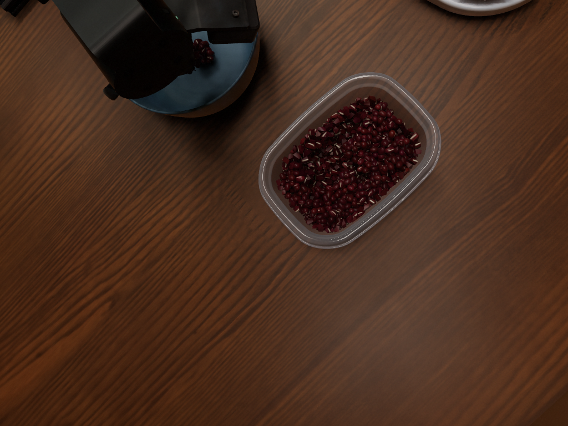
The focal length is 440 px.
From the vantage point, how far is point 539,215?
427 mm

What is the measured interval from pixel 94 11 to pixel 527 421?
0.48 meters

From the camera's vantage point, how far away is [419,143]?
413 mm

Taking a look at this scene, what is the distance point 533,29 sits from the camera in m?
0.44

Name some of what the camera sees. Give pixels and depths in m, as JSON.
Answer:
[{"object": "clear plastic container", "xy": [360, 82], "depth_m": 0.404}]

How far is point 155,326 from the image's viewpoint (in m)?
0.49

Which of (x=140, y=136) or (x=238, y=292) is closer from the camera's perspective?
(x=238, y=292)

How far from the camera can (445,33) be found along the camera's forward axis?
1.510ft

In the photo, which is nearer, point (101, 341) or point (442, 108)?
point (442, 108)

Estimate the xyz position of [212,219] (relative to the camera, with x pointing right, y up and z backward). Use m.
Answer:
(-0.080, -0.008, -0.493)

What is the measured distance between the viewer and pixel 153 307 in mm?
497

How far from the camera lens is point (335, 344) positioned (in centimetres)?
45.4

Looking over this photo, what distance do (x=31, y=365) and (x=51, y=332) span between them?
0.05 m

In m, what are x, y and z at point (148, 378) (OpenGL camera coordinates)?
(-0.150, -0.184, -0.491)

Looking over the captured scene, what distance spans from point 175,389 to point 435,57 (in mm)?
452

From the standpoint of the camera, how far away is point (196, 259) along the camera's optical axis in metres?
0.49

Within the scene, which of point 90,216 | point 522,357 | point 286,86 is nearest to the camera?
point 522,357

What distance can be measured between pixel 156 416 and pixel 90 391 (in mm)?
86
